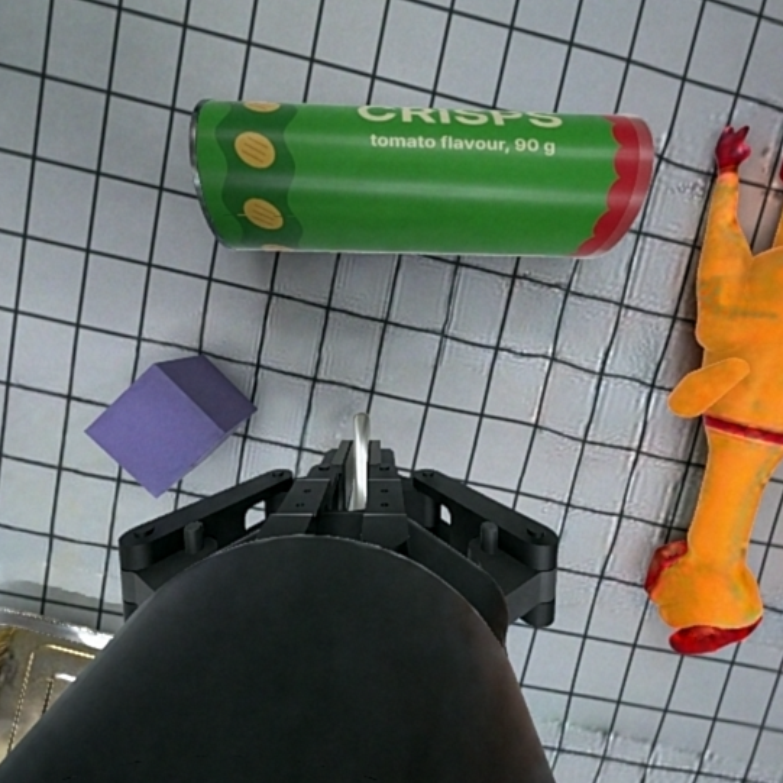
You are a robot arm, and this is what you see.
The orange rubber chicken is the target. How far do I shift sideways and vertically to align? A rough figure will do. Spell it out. twenty-three centimetres to the right, then four centimetres up
